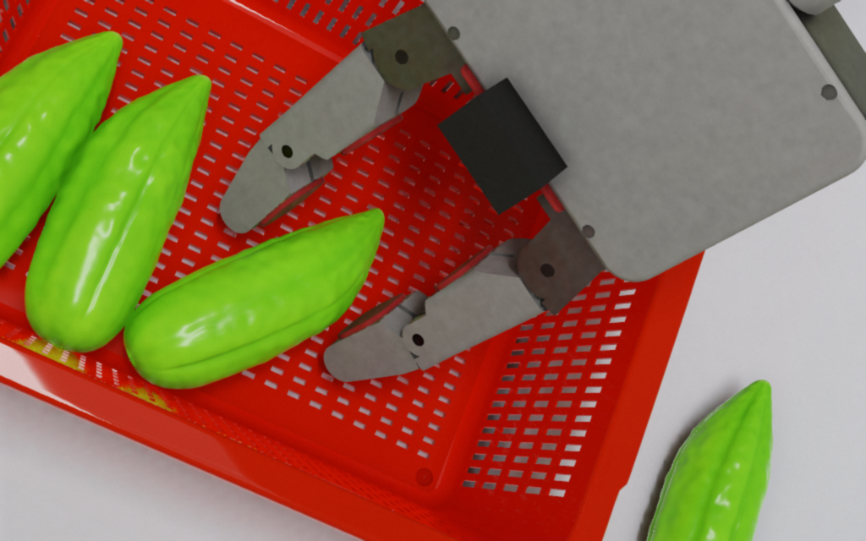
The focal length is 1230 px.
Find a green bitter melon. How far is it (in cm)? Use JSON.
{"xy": [256, 291], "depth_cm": 53.5}
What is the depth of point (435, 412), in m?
0.610
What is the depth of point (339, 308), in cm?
55.8
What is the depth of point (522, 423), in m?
0.575
